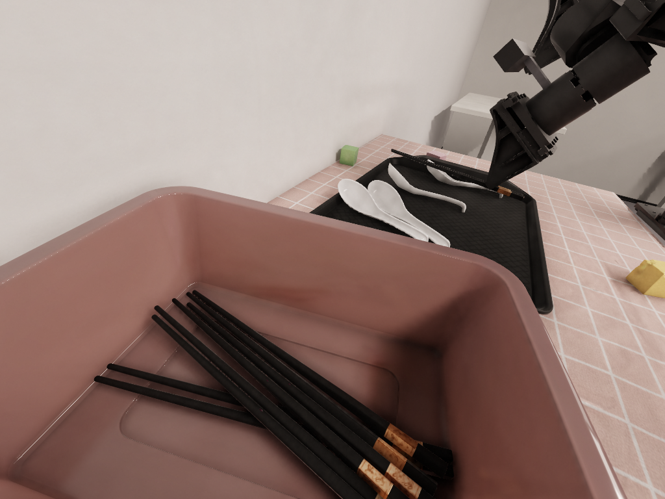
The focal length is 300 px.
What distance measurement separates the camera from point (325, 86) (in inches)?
19.09

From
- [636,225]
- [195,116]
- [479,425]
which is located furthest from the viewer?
[636,225]

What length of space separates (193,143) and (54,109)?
111 mm

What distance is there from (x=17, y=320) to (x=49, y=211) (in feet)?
0.263

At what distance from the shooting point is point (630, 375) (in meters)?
0.267

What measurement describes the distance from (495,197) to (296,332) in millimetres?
502

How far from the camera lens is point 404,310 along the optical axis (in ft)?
0.824

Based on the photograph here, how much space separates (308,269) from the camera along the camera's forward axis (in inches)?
10.08

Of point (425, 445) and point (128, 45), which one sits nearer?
point (425, 445)

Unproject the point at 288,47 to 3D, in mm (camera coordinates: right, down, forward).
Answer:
(-55, -249, 366)

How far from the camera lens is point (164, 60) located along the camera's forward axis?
0.236 meters

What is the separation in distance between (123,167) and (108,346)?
0.136m

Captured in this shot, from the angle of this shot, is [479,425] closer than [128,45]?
Yes

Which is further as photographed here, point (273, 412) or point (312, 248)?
point (312, 248)

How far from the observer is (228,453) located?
17.7 cm

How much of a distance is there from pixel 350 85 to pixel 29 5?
49.2 centimetres

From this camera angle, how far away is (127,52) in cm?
21.0

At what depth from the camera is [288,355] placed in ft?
0.731

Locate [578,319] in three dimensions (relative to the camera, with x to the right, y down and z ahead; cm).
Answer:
(26.5, 7.6, 32.0)

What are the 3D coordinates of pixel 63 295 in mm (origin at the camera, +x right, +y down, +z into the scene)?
(-162, 28, 179)

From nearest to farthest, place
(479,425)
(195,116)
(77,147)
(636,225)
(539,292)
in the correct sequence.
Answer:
(479,425) < (77,147) < (195,116) < (539,292) < (636,225)

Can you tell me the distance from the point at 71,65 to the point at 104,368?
0.648 ft

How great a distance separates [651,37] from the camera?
30.3 centimetres
